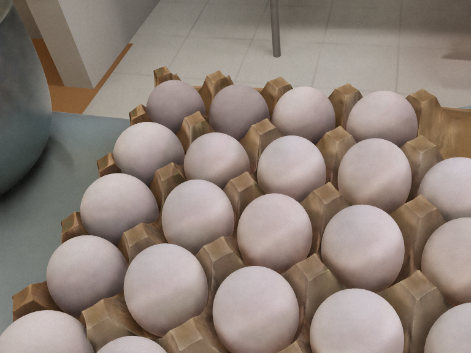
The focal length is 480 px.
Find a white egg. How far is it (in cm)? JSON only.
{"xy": [163, 294], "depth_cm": 22.8}
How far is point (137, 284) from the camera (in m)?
0.23
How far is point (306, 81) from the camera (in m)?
1.87
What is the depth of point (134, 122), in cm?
33.0
